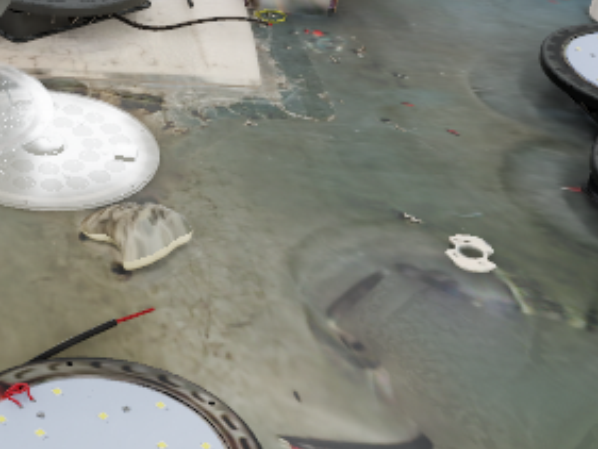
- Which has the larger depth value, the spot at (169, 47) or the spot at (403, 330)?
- The spot at (169, 47)
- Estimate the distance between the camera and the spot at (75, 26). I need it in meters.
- Approximately 1.382 meters
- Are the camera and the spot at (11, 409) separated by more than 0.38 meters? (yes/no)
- Yes
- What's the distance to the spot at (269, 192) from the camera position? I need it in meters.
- Approximately 1.201 meters
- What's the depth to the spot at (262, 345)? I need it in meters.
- Approximately 1.022 meters
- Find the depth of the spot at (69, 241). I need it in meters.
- Approximately 1.093 meters
